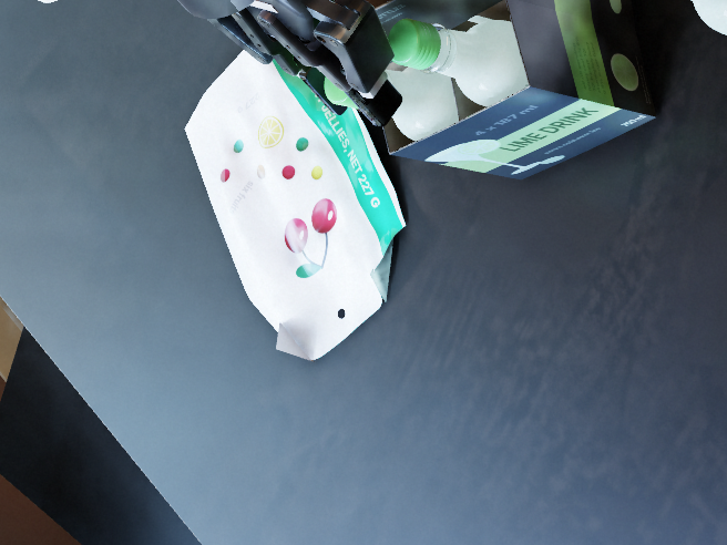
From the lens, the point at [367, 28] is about one hundred nineteen centimetres away.
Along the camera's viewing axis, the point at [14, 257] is one hundred seventy-eight centimetres out.
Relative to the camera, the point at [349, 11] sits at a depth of one hundred eighteen centimetres.
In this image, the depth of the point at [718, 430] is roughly one hundred twenty-seven centimetres.
